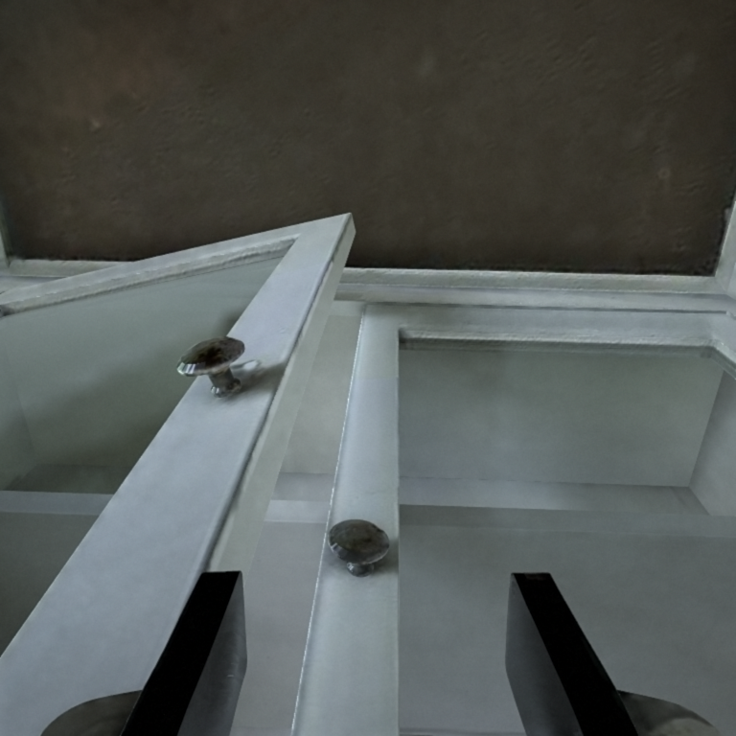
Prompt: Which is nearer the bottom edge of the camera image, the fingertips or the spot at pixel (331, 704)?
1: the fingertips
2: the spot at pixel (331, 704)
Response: 2

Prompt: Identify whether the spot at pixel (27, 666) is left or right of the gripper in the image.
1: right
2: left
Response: 2

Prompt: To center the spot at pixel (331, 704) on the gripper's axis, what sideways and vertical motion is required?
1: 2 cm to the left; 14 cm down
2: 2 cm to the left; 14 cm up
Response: 1

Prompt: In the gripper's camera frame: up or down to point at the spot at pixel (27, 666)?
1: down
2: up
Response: 1

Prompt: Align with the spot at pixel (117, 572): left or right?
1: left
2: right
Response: 1

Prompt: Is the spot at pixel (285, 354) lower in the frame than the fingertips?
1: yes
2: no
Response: 2

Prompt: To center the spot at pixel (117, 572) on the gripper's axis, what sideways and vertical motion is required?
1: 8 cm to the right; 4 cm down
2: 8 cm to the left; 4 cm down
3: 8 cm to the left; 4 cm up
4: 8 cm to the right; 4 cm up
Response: 2

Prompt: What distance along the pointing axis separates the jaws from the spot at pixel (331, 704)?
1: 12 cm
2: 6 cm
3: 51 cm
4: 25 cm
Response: 1

